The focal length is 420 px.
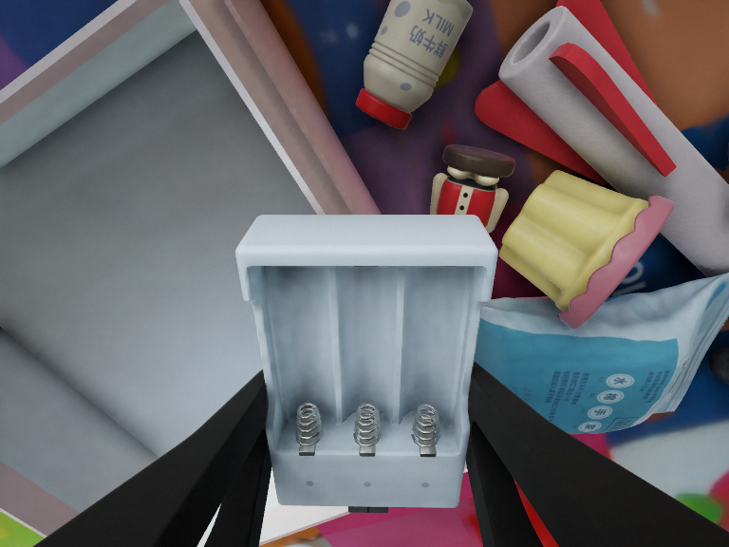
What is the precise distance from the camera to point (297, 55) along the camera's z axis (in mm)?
159

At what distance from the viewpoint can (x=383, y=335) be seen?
10.0 centimetres

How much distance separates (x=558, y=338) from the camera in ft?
0.575

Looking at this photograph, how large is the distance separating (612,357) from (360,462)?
5.11 inches

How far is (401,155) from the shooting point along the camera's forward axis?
17.8cm

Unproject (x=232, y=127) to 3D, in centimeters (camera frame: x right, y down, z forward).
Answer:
(-5.2, -5.8, 16.8)

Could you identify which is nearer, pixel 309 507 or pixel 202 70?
pixel 202 70

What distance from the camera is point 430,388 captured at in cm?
10.9

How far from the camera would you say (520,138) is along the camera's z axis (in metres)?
0.171

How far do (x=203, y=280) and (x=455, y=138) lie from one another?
13.1 centimetres

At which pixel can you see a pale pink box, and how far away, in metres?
[330,146], 0.147 metres

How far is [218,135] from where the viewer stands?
0.555ft

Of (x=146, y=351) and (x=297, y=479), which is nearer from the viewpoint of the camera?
(x=297, y=479)

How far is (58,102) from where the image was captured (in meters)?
0.132

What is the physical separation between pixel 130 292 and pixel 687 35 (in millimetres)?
259

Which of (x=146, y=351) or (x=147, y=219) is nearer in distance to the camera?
(x=147, y=219)

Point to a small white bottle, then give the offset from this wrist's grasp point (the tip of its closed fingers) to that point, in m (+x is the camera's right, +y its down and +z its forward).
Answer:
(424, 47), offset (0.019, -0.101, 0.025)

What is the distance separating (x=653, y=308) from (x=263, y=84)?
0.189 m

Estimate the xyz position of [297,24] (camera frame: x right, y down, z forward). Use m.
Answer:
(-0.024, -0.090, 0.154)
